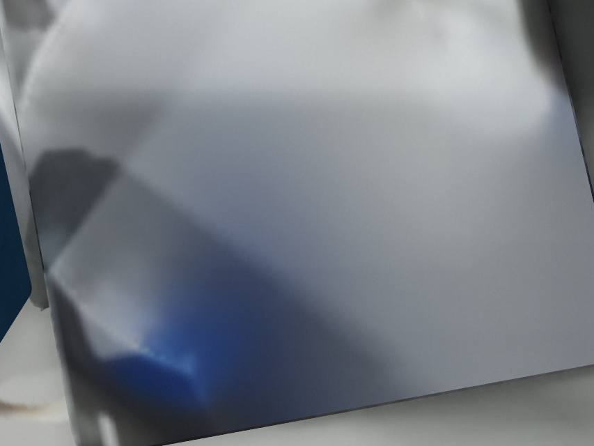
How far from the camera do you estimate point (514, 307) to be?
82mm

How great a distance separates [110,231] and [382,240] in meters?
0.04

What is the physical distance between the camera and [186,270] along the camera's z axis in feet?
0.28

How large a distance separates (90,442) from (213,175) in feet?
0.12

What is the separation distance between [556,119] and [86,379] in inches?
2.64

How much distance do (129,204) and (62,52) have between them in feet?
0.07

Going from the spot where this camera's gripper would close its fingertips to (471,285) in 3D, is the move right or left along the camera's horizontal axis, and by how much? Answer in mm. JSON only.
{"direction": "right", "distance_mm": 19}

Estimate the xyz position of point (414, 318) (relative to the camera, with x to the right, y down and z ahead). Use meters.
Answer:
(0.014, 0.012, 0.083)

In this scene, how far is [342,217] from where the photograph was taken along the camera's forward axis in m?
0.09

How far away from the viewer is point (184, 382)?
8.6 cm

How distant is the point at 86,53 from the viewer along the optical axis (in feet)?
0.29

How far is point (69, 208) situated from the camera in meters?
0.09

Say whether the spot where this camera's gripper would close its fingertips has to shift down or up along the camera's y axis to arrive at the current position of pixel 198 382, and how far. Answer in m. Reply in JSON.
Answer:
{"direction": "down", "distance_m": 0.022}

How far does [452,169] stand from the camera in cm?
8.4

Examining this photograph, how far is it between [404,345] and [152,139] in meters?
0.04

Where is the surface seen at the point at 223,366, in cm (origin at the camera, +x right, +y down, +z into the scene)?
(-0.9, 1.8, 8.5)

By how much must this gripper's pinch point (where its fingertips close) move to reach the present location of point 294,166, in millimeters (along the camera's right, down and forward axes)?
(-3, -6, 3)

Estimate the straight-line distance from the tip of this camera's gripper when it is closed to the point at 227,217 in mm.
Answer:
12

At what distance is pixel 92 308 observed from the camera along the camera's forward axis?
0.286 feet

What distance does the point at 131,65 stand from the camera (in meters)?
0.09

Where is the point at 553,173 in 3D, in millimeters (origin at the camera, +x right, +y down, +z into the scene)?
(31, -6, 83)

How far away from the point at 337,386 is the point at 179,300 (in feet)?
0.07
